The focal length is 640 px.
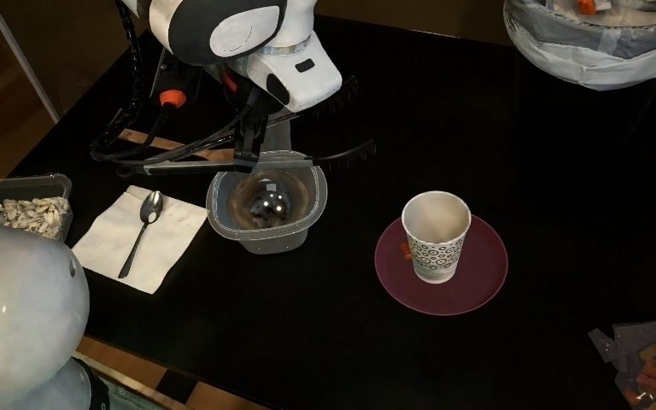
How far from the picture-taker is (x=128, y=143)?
1.152m

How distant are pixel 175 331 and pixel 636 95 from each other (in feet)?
2.392

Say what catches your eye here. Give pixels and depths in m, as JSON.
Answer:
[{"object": "pink plate", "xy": [406, 285], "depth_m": 0.902}, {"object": "white napkin", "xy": [178, 226], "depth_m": 1.012}, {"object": "silver metal spoon", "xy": [150, 203], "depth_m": 1.040}, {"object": "white patterned paper cup", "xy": [430, 237], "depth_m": 0.916}, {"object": "clear plastic container", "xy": [11, 190], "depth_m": 1.033}, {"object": "black trash bin", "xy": [565, 58], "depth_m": 0.841}]

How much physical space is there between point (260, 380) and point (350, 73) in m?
0.623

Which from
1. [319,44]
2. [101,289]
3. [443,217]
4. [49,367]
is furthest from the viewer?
[101,289]

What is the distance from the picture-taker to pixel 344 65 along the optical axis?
4.047 feet

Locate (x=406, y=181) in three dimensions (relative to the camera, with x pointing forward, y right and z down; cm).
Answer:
(103.0, 12.6, -3.8)

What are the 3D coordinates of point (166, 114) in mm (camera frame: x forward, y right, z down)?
(595, -150, -84)

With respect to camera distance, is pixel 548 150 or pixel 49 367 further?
pixel 548 150

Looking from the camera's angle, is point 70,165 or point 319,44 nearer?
point 319,44

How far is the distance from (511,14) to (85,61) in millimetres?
1340

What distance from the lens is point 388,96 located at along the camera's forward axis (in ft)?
3.822

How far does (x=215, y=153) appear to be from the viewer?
110.2cm

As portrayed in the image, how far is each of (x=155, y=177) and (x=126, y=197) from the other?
0.200 feet

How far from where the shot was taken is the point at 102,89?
4.135ft

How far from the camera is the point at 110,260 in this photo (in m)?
0.981

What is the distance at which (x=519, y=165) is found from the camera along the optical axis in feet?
3.373

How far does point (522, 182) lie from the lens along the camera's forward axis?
1.005 m
